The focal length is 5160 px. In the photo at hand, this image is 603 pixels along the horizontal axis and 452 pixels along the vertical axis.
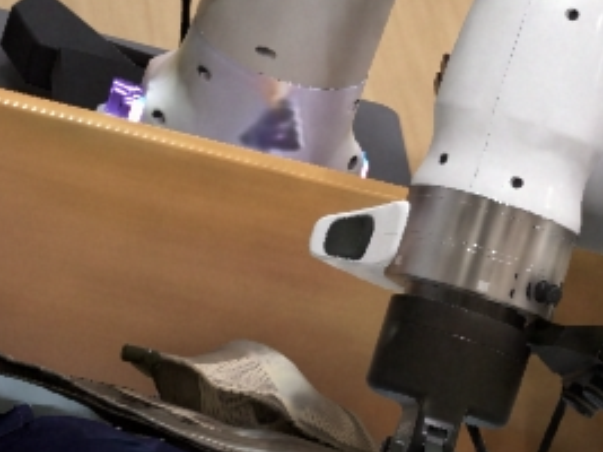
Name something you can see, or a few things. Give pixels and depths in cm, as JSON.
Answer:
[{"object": "hat", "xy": [269, 439], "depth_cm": 279.1}]

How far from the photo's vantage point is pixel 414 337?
2.533 metres

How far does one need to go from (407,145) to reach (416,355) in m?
0.975

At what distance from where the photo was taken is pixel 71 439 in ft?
8.734

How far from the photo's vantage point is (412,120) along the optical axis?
3.535 metres

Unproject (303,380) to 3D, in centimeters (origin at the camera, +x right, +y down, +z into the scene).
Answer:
(0.1, 8.5, 284.0)

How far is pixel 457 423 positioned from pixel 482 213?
0.103m

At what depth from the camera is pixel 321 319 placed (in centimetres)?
289.0

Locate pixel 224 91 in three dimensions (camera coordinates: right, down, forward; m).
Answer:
(-0.046, -0.080, 3.065)

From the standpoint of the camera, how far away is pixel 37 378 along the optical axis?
2.826 metres

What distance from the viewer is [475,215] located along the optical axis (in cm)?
252.8

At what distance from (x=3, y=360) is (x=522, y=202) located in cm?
41.7

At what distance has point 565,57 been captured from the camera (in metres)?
2.538

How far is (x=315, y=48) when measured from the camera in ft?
9.988
